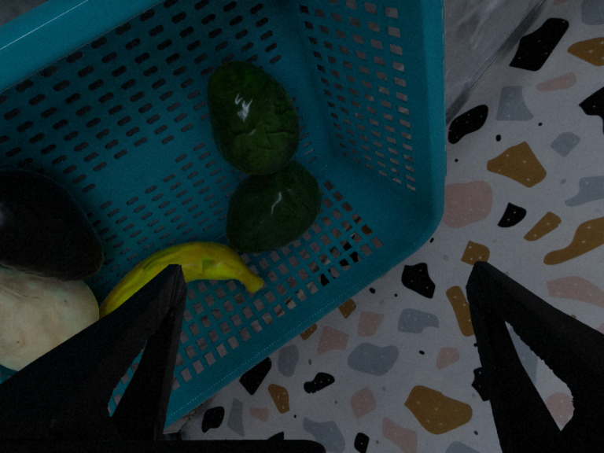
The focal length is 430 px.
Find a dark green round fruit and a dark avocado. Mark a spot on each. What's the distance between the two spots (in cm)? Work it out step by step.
Dark green round fruit: at (263, 225), depth ≈ 31.2 cm
Dark avocado: at (47, 224), depth ≈ 23.1 cm
Difference in the image plane ≈ 10.9 cm
Depth difference = 31.2 − 23.1 = 8.1 cm
Straight-line distance = √(difference in the image plane² + depth difference²) = √(10.9² + 8.1²) = 13.6 cm
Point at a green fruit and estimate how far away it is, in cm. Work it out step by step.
Pixel: (244, 128)
Edge pixels: (242, 60), (265, 174)
Apparent size = √((265 − 242)² + (174 − 60)²) = 116 px
Actual size ≈ 7.1 cm
Distance from the camera = focal length × actual size ÷ apparent size = 430 × 7.1 ÷ 116 = 26.3 cm
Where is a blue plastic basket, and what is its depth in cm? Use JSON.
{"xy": [378, 208], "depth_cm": 35.5}
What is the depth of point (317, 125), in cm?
34.7
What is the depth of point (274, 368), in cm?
54.7
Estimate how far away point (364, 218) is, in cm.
35.4
